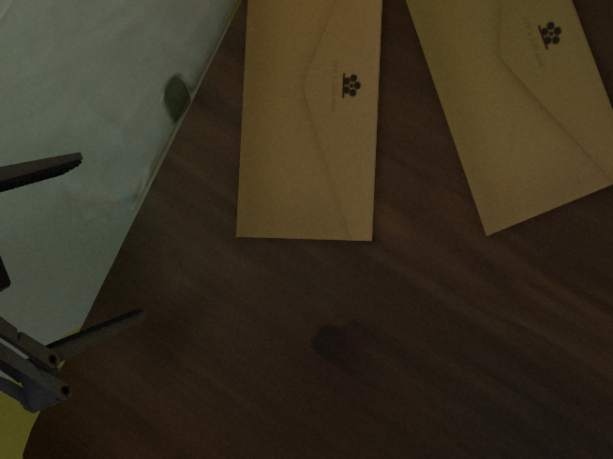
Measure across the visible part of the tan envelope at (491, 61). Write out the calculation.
True size ≈ 10.7 cm
Edge pixels: (434, 83), (581, 27)
Size in the image = √((581 - 434)² + (83 - 27)²) = 157 px
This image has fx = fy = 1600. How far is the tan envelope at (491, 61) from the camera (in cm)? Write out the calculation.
Depth = focal length × true size / size in the image = 1600 × 10.7 / 157 = 109.0 cm
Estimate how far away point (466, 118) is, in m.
1.051
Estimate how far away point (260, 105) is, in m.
1.127
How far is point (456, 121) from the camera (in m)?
1.054
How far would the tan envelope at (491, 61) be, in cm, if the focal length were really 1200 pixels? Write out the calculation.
Depth = focal length × true size / size in the image = 1200 × 10.7 / 157 = 81.8 cm
